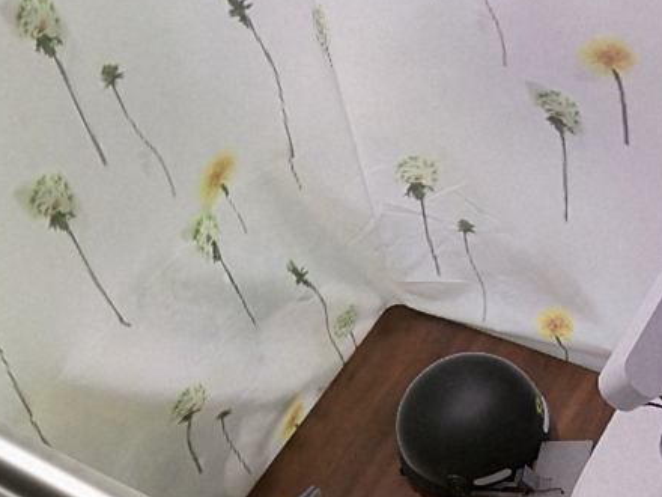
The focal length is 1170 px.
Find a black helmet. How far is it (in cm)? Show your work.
Position in the image: (471, 407)
Opposite edges: (397, 425), (551, 425)
Size in the image = 551 - 397 = 154 px
Actual size: about 24.1 cm
Distance = focal length * actual size / size in the image = 1170 * 24.1 / 154 = 183.1 cm
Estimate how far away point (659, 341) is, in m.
0.965
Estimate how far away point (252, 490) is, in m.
1.947
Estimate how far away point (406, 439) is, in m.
1.824
